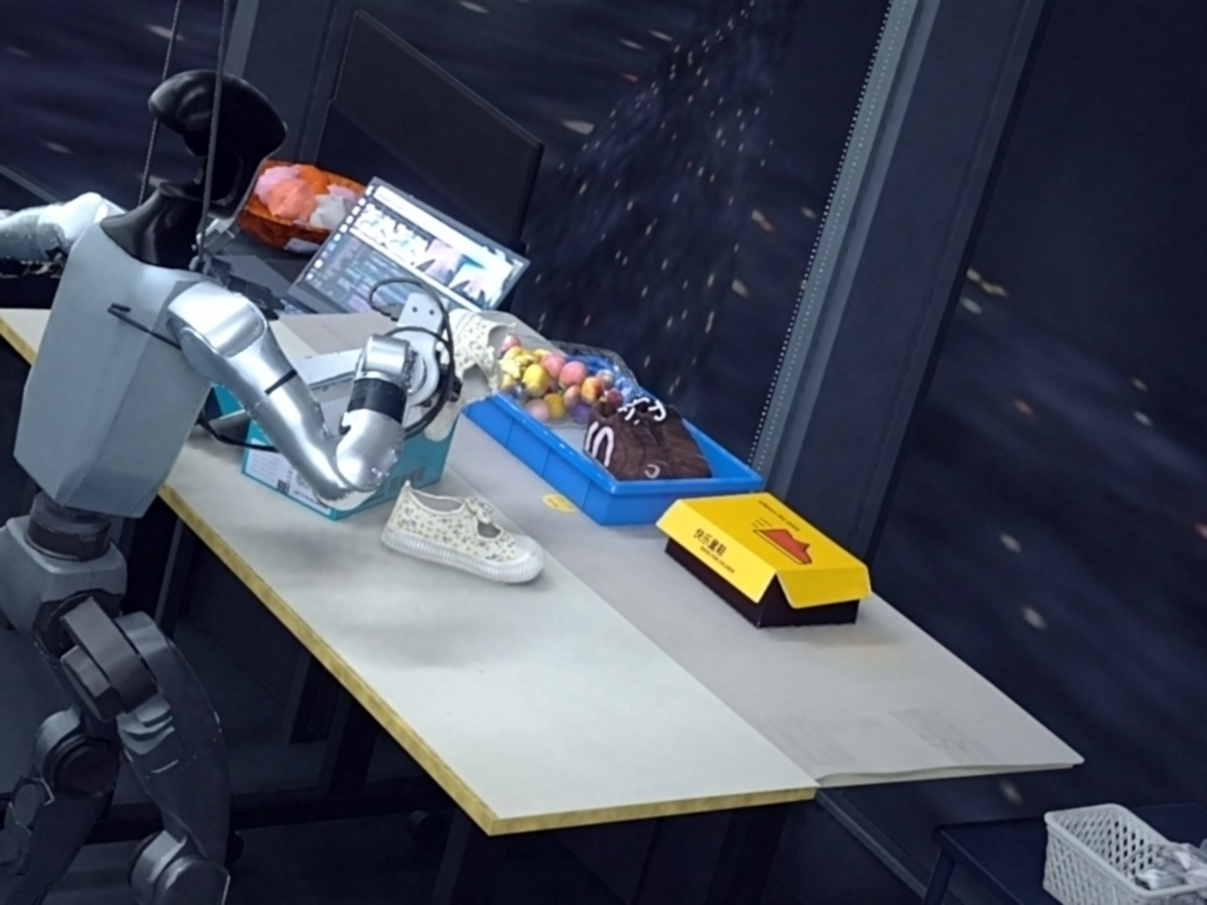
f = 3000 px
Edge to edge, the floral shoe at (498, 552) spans 0.3 ft.
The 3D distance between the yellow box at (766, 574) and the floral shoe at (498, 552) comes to 1.0 ft.
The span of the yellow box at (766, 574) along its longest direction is 0.8 ft.
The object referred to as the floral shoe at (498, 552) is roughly 0.6 ft long.
